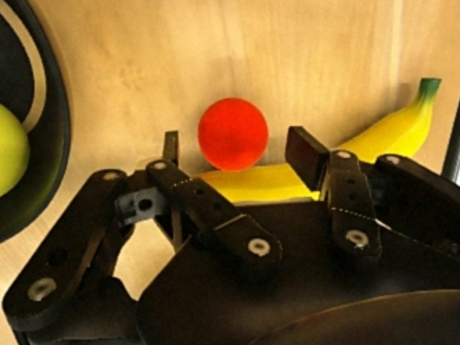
<question>Tell me how wide the red sphere is.</question>
<answer>about 4.1 cm</answer>
<question>What's the camera depth reading for the red sphere?</question>
<answer>about 14.6 cm</answer>
